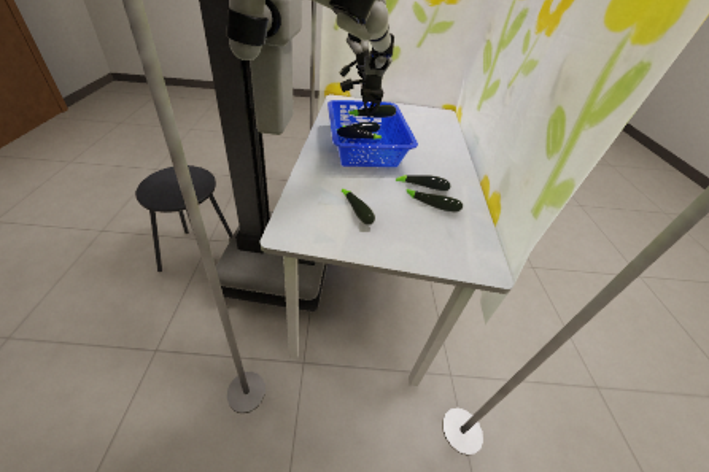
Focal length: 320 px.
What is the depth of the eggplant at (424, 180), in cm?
99.1
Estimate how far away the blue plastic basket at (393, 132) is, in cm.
110.8
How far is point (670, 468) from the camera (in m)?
1.10
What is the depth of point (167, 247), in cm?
169.8
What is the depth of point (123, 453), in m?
1.03
